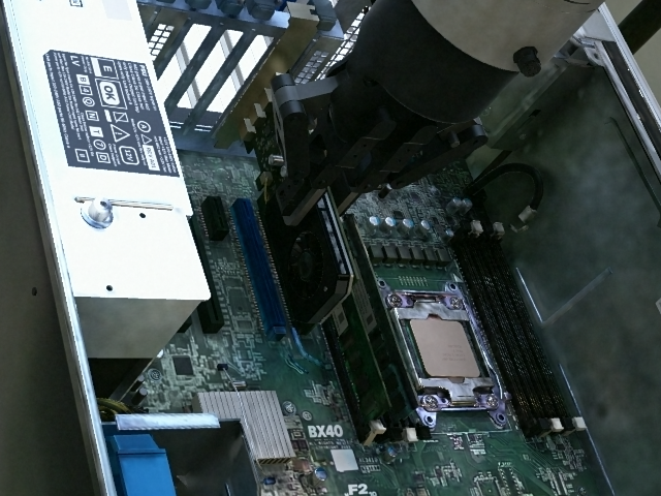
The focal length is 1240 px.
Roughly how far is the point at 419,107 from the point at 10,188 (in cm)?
19.1

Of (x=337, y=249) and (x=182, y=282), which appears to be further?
(x=337, y=249)

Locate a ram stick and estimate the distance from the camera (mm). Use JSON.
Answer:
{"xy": [354, 357], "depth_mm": 718}

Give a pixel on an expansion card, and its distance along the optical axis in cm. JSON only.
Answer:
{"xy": [308, 248], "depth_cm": 68.2}

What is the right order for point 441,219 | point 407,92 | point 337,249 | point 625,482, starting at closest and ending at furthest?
point 407,92
point 337,249
point 625,482
point 441,219

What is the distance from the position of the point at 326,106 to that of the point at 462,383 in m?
0.215

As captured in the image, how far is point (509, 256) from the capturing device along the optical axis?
2.845ft

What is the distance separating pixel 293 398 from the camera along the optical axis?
0.702 m

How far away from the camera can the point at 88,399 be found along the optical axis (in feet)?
1.496

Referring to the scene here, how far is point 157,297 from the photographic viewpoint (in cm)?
50.0

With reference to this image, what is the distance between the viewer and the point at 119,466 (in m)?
0.452

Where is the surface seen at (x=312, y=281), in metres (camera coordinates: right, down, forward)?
(-0.010, 0.018, 0.678)

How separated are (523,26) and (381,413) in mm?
254

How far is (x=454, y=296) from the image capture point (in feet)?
2.665

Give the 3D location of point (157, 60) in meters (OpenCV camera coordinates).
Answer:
(-0.097, -0.105, 0.697)

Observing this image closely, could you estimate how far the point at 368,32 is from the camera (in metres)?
0.586

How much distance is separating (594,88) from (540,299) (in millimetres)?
145

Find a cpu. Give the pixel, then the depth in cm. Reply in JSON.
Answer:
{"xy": [452, 362], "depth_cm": 77.3}

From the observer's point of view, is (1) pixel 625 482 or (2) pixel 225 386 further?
(1) pixel 625 482

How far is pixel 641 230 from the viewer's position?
76.9cm
